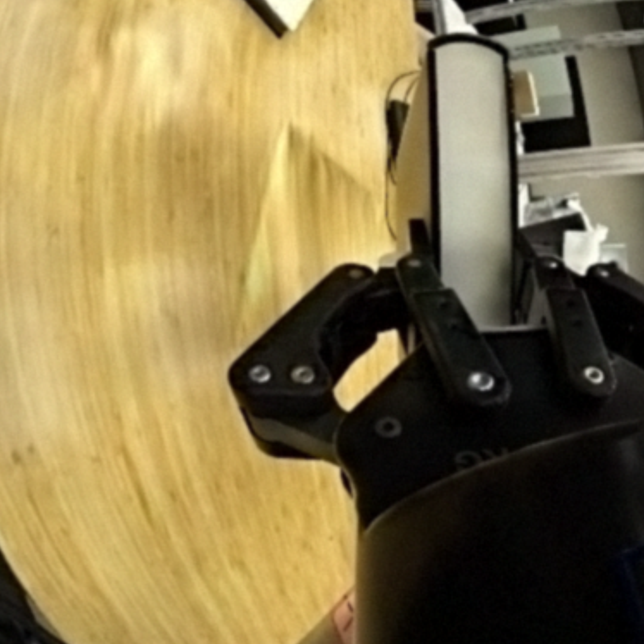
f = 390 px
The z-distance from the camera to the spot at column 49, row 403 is 0.23 metres.
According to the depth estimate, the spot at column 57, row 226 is 0.23 metres from the camera.
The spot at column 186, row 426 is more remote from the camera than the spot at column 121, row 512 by 0.05 metres.
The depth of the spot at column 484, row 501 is 0.04 metres.
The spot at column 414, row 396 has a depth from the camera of 0.08 metres.
